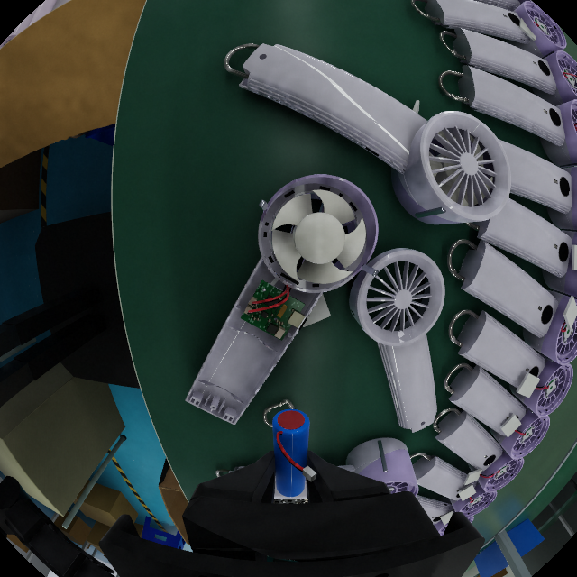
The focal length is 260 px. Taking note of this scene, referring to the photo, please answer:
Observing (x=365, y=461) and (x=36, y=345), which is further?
(x=36, y=345)

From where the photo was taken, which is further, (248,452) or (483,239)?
(248,452)

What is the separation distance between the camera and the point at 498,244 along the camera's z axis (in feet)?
0.493

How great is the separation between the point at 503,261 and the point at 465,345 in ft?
0.241

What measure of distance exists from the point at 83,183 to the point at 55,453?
1.156 meters

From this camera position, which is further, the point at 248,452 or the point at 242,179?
the point at 248,452

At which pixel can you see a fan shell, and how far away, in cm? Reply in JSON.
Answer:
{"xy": [422, 181], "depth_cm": 11.4}

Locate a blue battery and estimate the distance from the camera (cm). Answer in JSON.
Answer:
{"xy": [293, 477], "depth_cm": 12.0}

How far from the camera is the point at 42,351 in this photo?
427 millimetres

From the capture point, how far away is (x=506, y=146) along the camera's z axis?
4.92 inches

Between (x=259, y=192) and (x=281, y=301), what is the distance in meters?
0.073

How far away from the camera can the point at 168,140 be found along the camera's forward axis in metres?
0.148

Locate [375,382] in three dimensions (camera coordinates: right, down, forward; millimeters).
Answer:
(71, 77, 195)

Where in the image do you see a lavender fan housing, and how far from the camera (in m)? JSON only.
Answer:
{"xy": [242, 371], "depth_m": 0.172}

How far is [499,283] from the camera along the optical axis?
14.8 centimetres

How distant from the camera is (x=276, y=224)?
0.123 meters

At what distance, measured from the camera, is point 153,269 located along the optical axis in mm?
170

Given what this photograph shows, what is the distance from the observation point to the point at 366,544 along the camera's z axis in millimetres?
40

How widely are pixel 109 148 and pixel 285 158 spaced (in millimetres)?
1111

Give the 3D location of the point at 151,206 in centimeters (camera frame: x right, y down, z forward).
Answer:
(-9.7, -5.8, 15.9)
